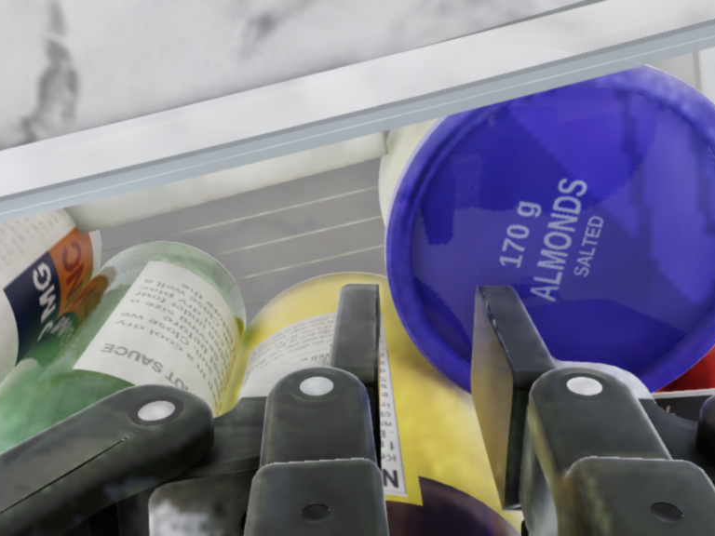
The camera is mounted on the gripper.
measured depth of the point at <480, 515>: 140 mm.
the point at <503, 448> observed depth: 105 mm.
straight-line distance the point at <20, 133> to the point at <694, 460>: 216 mm.
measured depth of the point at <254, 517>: 61 mm.
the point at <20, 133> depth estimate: 234 mm.
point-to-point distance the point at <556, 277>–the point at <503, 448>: 81 mm.
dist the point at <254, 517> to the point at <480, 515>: 89 mm.
